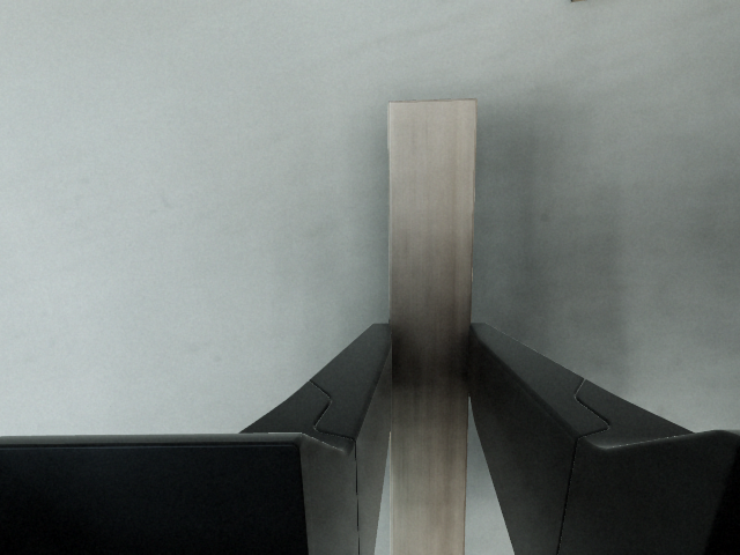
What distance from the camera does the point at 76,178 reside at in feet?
0.43

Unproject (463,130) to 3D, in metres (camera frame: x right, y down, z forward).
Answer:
(0.018, -0.029, 0.096)

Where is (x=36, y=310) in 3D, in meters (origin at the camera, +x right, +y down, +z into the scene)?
(-0.091, 0.009, 0.139)

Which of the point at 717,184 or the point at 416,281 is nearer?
the point at 416,281

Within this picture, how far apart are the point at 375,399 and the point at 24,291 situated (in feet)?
0.38

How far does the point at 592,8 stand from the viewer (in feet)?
0.40

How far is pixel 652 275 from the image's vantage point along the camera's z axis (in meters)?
0.13

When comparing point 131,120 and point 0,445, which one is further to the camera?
point 131,120

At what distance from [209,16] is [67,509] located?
0.396 ft

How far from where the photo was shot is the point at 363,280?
0.14 metres

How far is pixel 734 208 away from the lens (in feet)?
0.43

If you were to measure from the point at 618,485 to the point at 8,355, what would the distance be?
0.15 m

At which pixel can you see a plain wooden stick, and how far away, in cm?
[429, 146], 9.7 cm

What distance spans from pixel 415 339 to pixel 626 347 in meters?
0.07

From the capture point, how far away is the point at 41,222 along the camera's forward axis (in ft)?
0.44

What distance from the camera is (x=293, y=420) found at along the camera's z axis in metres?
0.06

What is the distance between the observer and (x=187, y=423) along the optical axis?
144 mm
